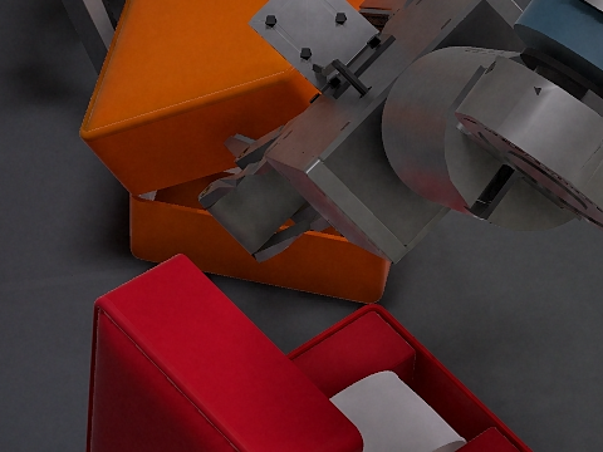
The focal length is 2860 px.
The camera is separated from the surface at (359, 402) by 1.051m.
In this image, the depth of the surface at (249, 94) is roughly 1.054m.
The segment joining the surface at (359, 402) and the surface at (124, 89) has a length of 0.153m.
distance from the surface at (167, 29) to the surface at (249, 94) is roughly 0.065m
